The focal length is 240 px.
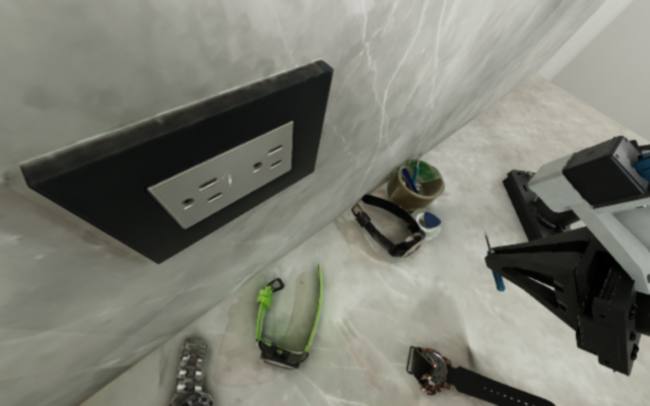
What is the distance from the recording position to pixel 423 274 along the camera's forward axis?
0.370m

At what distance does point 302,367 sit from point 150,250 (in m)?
0.245

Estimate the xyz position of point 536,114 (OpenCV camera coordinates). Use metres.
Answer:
(0.590, -0.247, 0.666)

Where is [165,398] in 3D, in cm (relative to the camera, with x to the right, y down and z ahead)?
(-16.9, 20.6, 25.2)

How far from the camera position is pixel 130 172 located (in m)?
0.084

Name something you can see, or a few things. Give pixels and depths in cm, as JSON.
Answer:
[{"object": "black watch", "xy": [362, 217], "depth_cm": 37.7}, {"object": "wall socket", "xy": [260, 149], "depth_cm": 12.1}, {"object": "bracelet watch", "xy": [193, 384], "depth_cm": 25.2}]

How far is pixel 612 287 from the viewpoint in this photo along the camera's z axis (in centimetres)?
15.6

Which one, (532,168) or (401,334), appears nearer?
(401,334)

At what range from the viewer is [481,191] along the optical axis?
48.1 centimetres

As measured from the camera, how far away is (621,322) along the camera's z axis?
0.469ft

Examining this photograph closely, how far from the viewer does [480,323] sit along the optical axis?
347 mm

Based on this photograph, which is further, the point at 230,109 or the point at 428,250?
the point at 428,250

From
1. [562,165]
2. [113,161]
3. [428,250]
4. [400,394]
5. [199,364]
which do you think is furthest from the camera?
[428,250]

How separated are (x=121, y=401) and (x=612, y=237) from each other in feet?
1.445

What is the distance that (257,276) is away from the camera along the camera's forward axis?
0.329 meters

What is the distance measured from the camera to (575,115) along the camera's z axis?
69.9 centimetres

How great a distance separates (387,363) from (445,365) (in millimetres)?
72

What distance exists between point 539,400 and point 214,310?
389 millimetres
